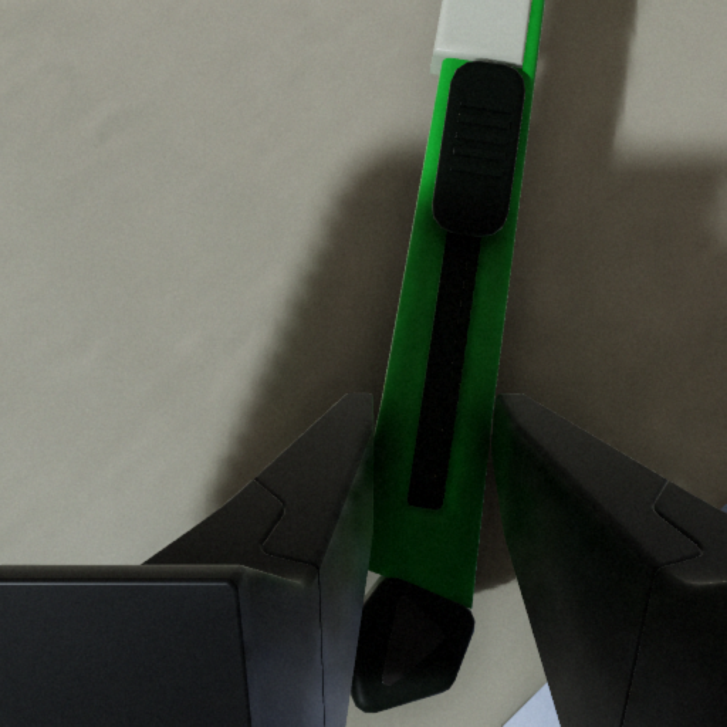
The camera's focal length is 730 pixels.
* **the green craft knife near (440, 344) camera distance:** 11.6 cm.
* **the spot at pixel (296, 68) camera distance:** 16.3 cm.
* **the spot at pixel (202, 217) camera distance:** 15.5 cm.
